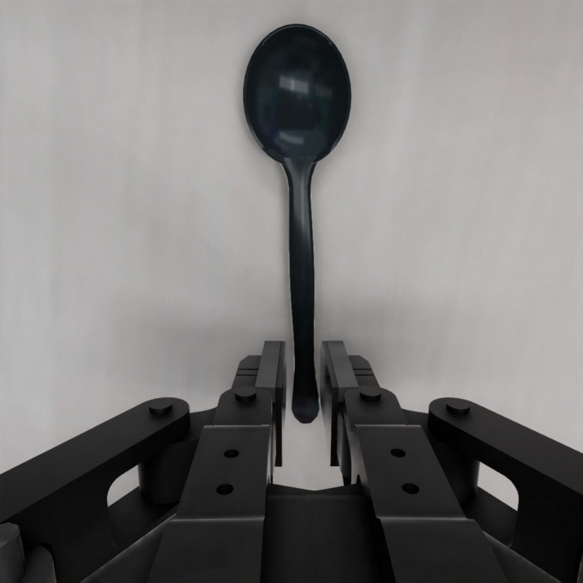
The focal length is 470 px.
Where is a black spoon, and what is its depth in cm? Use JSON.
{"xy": [286, 100], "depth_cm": 13.3}
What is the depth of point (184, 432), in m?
0.100
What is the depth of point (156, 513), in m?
0.098
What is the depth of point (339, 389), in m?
0.115
